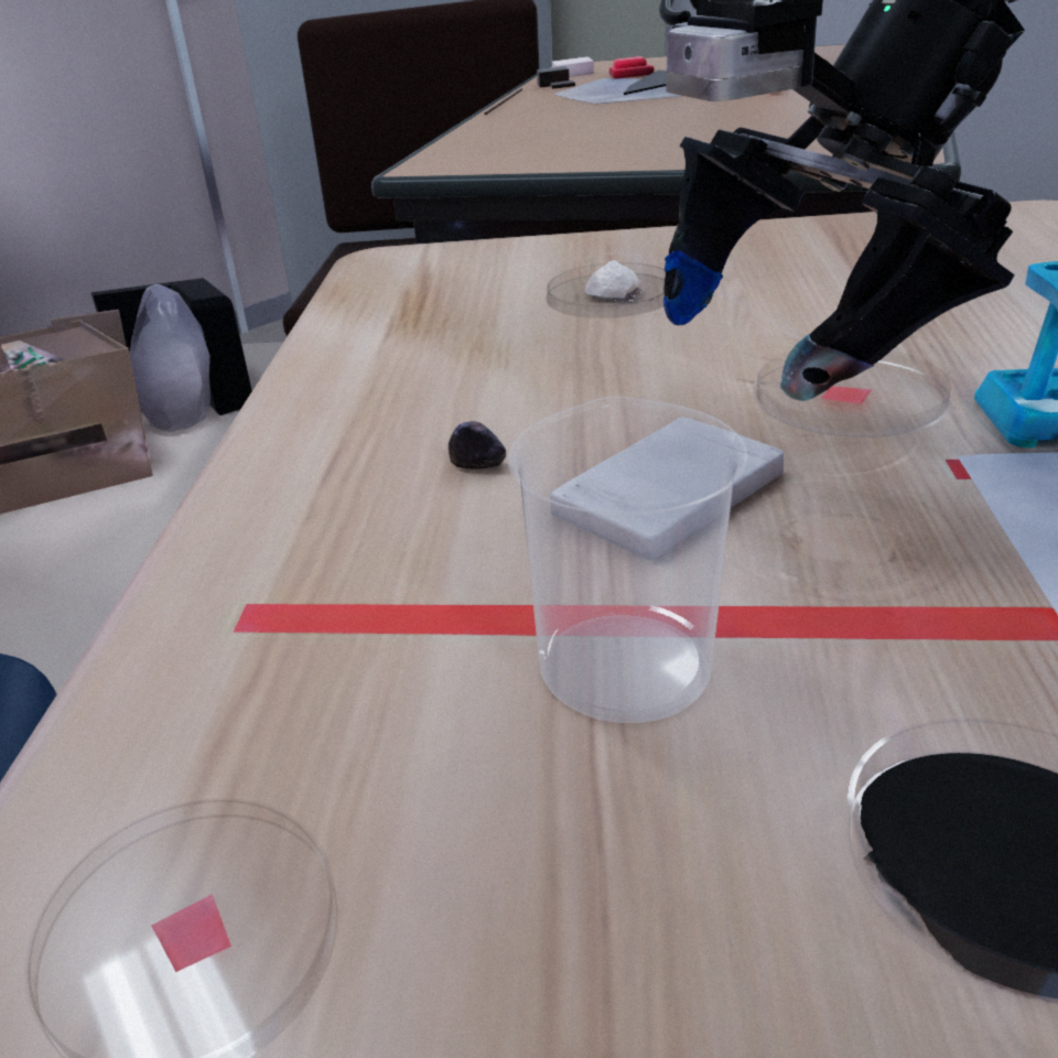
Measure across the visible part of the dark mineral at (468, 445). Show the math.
Physical span ≈ 2.9 cm
Edge pixels: (448, 445), (503, 445)
Apparent span = 503 - 448 = 55 px
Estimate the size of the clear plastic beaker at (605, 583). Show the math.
Physical span ≈ 11.6 cm
Edge pixels: (584, 714), (637, 399)
Apparent span = sqrt((637 - 584)^2 + (714 - 399)^2) = 319 px
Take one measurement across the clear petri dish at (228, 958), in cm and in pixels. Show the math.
Physical span ≈ 9.5 cm
Edge pixels: (33, 927), (337, 927)
Apparent span = 337 - 33 = 304 px
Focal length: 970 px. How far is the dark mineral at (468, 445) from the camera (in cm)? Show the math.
Depth = focal length * physical span / apparent span = 970 * 2.9 / 55 = 51.1 cm
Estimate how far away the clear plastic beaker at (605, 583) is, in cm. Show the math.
Depth = focal length * physical span / apparent span = 970 * 11.6 / 319 = 35.3 cm
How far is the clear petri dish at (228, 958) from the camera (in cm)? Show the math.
Depth = focal length * physical span / apparent span = 970 * 9.5 / 304 = 30.3 cm
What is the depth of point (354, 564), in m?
0.450
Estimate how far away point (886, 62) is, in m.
0.379
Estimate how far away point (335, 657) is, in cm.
39.5
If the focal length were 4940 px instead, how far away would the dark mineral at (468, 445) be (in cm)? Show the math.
Depth = focal length * physical span / apparent span = 4940 * 2.9 / 55 = 260.5 cm
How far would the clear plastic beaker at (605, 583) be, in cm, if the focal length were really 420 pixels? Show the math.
Depth = focal length * physical span / apparent span = 420 * 11.6 / 319 = 15.3 cm
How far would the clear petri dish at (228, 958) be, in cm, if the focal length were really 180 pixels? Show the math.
Depth = focal length * physical span / apparent span = 180 * 9.5 / 304 = 5.6 cm
